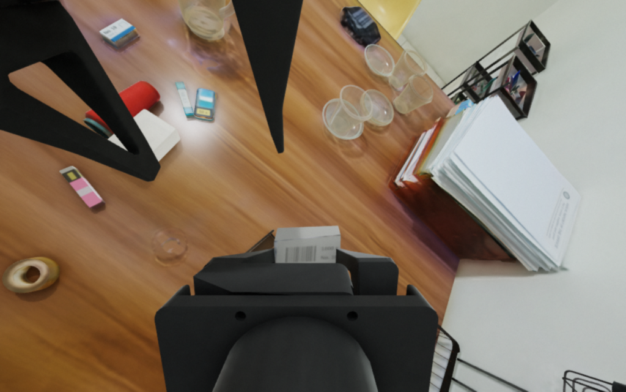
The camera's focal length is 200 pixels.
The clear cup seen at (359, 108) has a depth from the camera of fifty-two centimetres.
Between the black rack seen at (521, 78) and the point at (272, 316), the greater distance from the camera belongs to the black rack seen at (521, 78).
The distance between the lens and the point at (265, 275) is nine centimetres.
